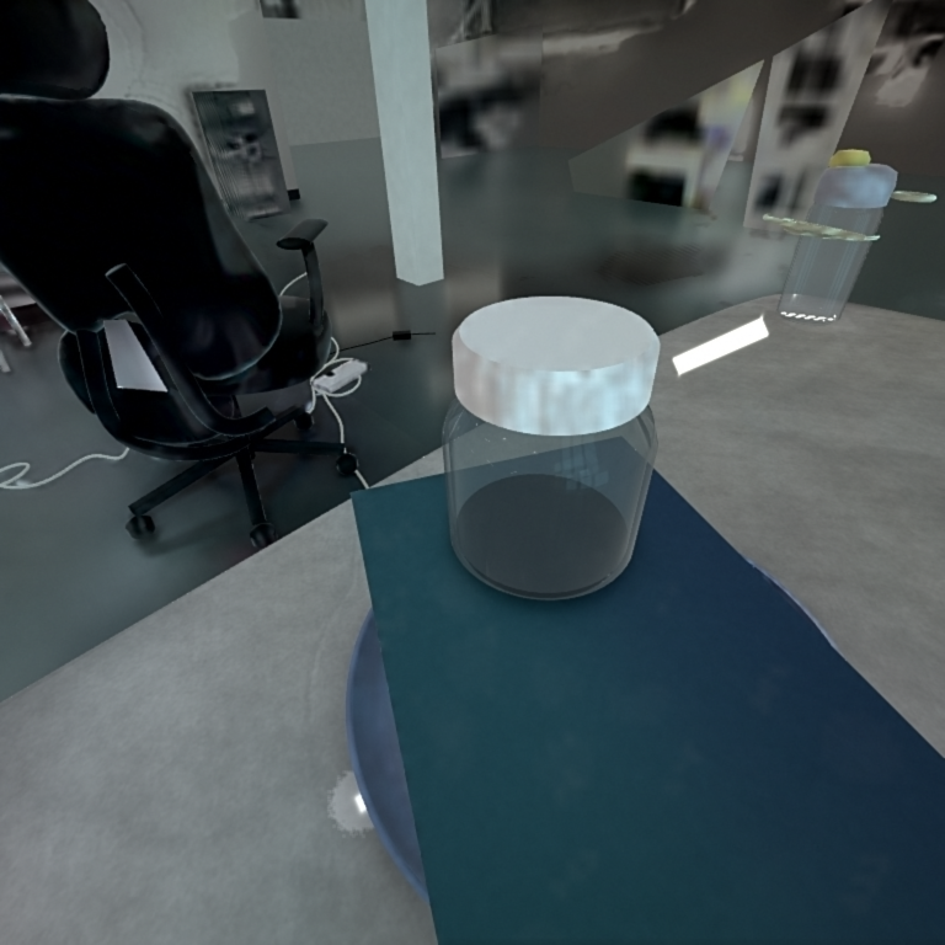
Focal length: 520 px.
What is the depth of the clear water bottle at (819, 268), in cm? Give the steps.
Real span ≈ 14.4 cm
Endpoints: (815, 325), (824, 204)
Apparent span = √((824 - 815)² + (325 - 204)²) = 121 px
Distance = focal length × real span / apparent span = 520 × 14.4 / 121 = 61.9 cm
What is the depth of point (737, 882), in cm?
13.0
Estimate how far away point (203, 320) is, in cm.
107.9
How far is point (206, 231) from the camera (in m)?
0.994
